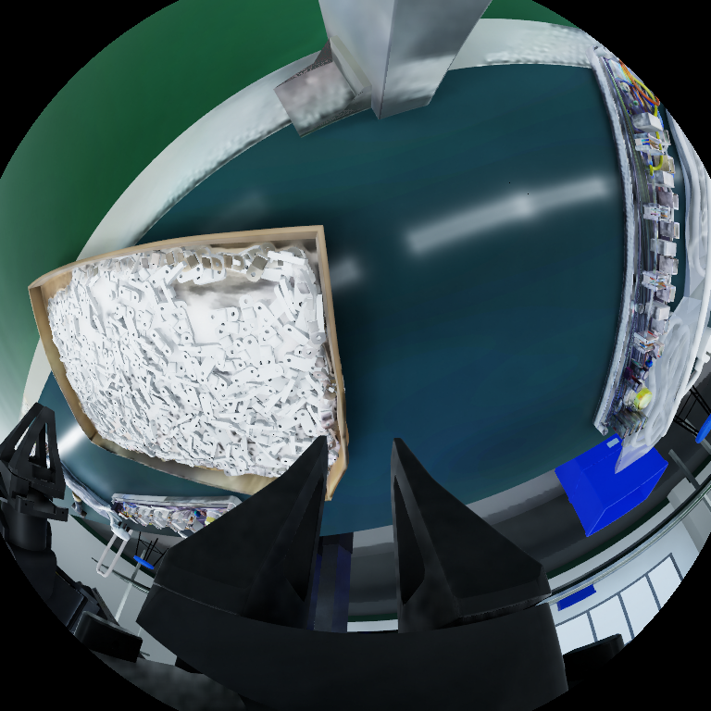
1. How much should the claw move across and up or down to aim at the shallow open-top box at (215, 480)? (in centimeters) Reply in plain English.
12.4 cm to the left and 10.2 cm down to line up with the shallow open-top box at (215, 480).
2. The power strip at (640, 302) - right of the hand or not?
yes
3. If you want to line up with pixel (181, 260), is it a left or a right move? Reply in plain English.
My answer: left.
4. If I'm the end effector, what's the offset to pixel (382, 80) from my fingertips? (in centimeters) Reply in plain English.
The move is 0.8 cm to the right, 14.5 cm up and 2.6 cm forward.
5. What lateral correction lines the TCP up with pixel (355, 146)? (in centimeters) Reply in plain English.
Maybe 0.4 cm to the left.
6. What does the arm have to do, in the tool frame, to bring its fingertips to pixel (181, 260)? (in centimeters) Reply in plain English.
The fingertips will meet pixel (181, 260) after a gripper-frame move of 9.8 cm to the left, 7.3 cm up and 5.0 cm forward.
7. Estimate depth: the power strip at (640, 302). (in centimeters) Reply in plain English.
The depth is 12.6 cm.
